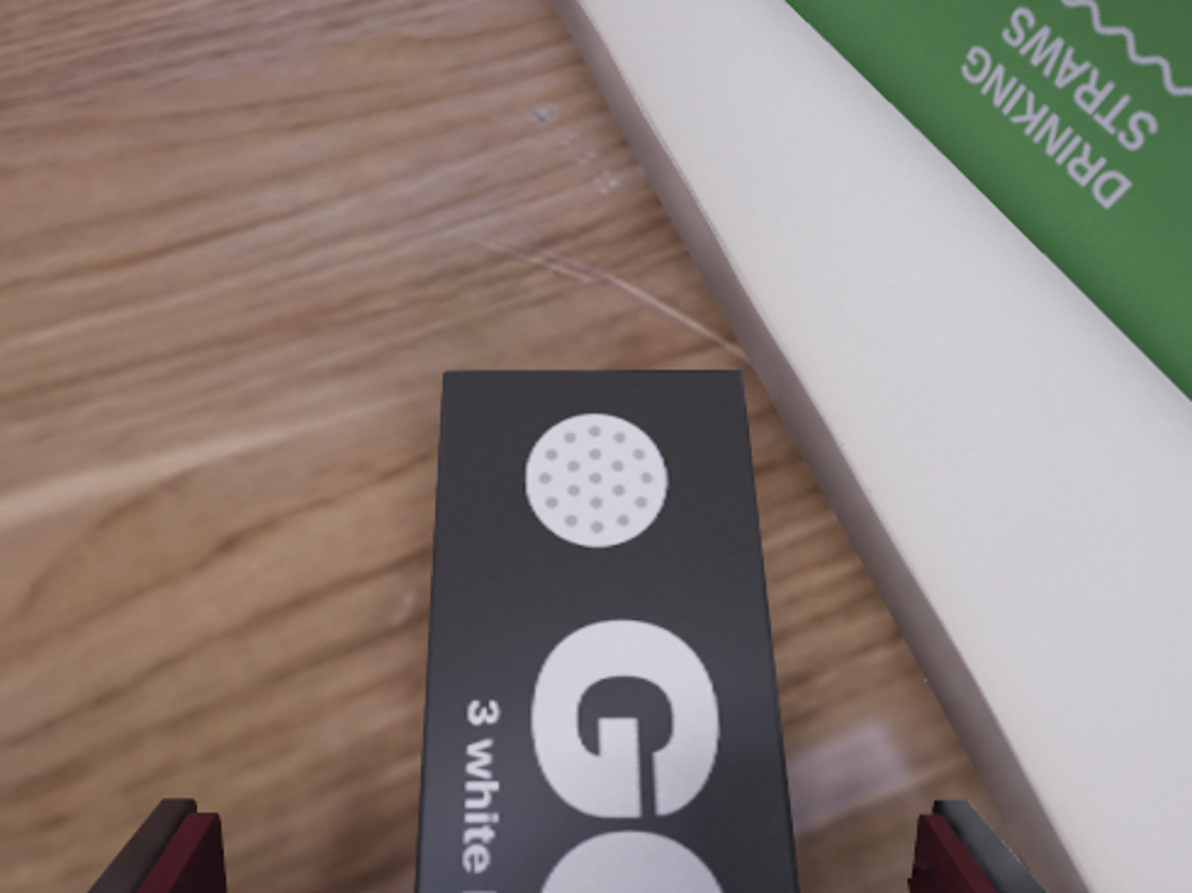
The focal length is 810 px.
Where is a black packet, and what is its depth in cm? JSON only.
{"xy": [675, 762], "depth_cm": 9.1}
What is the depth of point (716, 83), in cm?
16.5
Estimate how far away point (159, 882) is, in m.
0.074
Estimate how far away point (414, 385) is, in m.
0.153
